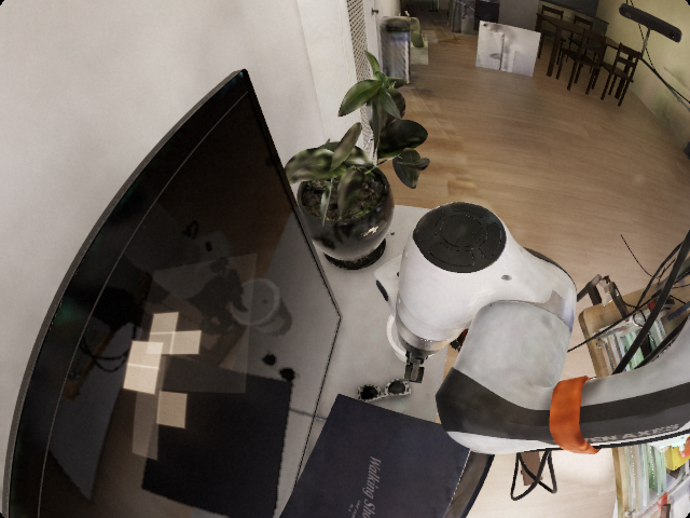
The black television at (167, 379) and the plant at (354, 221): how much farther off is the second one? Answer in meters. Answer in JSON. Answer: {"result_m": 0.415}
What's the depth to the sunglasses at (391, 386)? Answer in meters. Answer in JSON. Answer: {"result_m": 0.611}
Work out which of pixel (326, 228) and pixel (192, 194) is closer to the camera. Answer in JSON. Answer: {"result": "pixel (192, 194)"}
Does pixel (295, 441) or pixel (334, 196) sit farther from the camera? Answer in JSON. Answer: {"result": "pixel (334, 196)"}
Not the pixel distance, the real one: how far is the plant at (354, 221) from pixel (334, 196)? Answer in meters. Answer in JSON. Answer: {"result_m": 0.107}
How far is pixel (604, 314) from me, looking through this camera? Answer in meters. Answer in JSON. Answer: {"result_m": 0.520}
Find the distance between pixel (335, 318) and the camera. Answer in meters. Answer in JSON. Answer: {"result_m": 0.644}
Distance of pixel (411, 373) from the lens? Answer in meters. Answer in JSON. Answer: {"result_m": 0.392}
